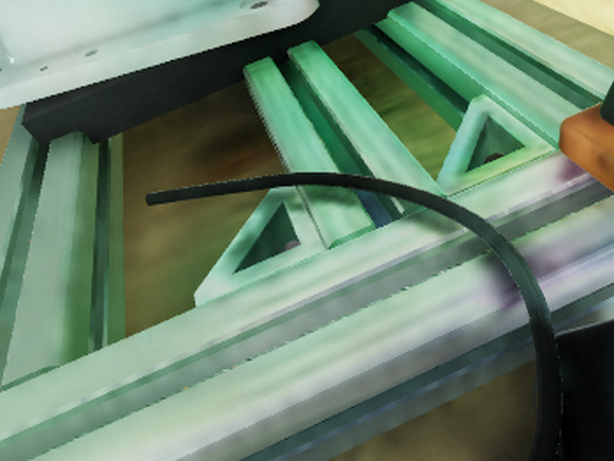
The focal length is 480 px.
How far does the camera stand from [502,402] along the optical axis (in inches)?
5.09

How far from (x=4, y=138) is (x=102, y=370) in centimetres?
27.1

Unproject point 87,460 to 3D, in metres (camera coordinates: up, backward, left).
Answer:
(-0.049, -0.111, 0.047)

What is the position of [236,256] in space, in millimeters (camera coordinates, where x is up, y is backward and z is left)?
(-7, -145, 20)

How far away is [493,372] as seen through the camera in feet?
0.42

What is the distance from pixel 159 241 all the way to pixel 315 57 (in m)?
0.11

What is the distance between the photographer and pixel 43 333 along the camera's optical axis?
0.14m

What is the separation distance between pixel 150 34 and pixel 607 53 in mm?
216

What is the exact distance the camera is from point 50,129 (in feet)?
0.72

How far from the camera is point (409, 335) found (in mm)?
108

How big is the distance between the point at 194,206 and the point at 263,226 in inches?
3.33

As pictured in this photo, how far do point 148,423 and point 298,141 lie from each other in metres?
0.10

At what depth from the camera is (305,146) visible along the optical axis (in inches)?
6.61

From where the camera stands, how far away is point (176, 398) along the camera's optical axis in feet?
0.38

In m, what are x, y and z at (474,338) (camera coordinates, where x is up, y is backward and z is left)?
(-0.025, -0.113, -0.040)

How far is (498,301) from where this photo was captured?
108mm

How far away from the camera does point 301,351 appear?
0.11m
